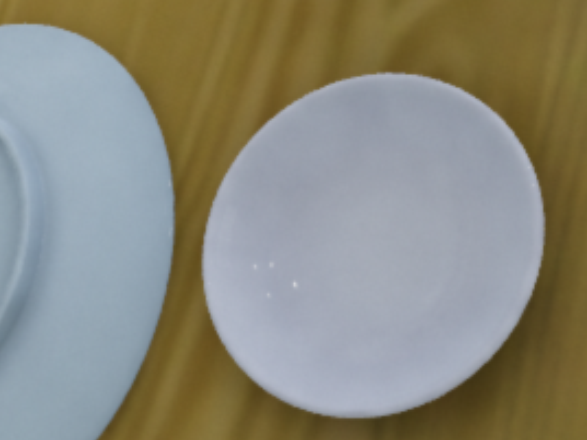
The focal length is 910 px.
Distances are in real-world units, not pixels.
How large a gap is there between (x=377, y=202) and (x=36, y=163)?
0.129 meters

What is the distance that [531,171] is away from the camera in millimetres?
230

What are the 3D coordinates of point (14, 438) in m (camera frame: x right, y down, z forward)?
(-0.093, 0.073, 0.296)

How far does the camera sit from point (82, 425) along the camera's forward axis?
29.2cm

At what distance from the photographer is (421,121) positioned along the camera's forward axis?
25.6cm

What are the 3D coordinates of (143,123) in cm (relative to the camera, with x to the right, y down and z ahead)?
(-5.3, -3.4, 32.1)

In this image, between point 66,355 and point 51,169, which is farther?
point 51,169

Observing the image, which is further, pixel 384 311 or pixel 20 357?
pixel 20 357

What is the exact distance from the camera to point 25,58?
13.74 inches

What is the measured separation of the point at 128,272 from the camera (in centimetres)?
30.0

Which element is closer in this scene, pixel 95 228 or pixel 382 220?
pixel 382 220

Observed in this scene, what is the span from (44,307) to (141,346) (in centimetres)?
3.7

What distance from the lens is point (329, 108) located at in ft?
0.866

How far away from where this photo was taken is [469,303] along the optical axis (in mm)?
241

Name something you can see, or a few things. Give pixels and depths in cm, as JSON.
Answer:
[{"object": "upright white bowl", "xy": [386, 287], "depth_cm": 25.9}]

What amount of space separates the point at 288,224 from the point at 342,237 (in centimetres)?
1.7

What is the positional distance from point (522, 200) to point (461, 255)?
1.03 inches

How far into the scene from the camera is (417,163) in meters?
0.261
